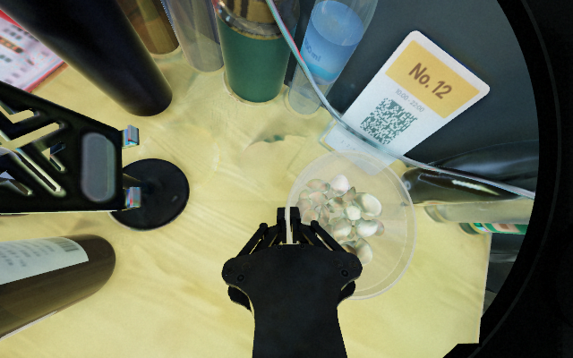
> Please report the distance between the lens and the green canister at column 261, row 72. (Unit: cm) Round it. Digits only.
23
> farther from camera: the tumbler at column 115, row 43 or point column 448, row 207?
point column 448, row 207
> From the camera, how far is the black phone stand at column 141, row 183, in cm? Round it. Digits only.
20
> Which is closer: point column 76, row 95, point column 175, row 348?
point column 175, row 348
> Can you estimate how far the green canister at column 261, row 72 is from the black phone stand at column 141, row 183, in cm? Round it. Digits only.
20
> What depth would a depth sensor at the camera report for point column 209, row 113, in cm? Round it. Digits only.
28
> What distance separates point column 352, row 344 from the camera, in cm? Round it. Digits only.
25
